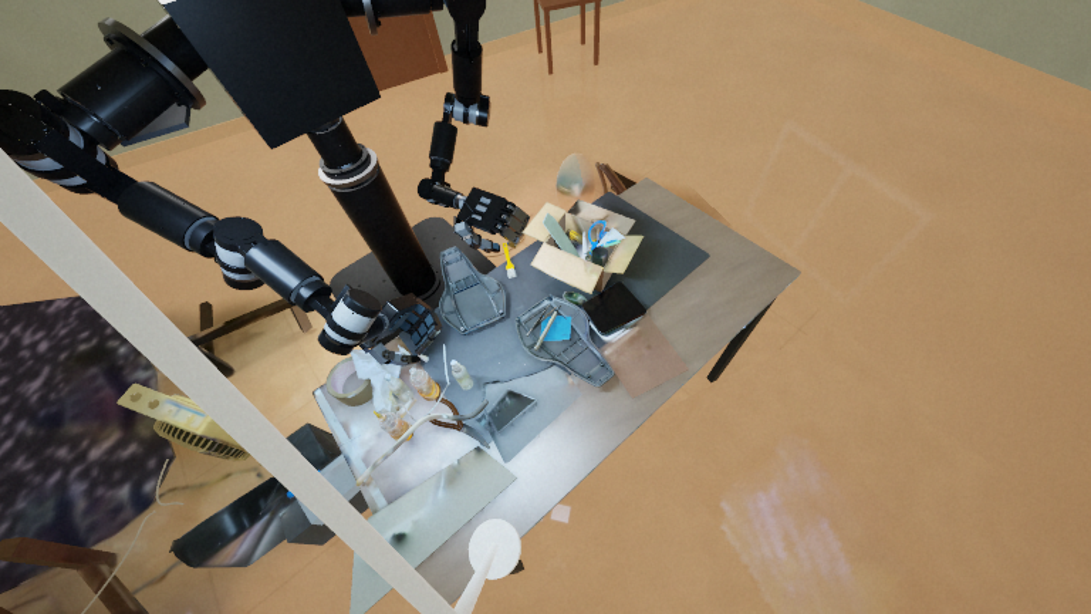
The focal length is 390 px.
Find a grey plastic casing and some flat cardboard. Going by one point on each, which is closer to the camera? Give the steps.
Grey plastic casing: at (470, 290), depth ≈ 113.0 cm
Flat cardboard: at (647, 347), depth ≈ 98.5 cm
Depths: 98.5 < 113.0
Closer: flat cardboard
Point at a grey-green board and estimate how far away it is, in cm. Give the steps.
Position in the image: (426, 509)
Edge pixels: (425, 480), (464, 524)
Span in pixels = √((464 - 425)² + (524 - 480)²) = 59 px
Actual span ≈ 12.6 cm
Depth = focal length · actual span / span in pixels = 390 · 12.6 / 59 = 83.3 cm
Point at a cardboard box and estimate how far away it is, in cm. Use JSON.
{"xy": [550, 259], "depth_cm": 104.3}
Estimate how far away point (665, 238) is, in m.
1.18
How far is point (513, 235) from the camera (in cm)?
108.5
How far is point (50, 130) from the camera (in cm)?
60.6
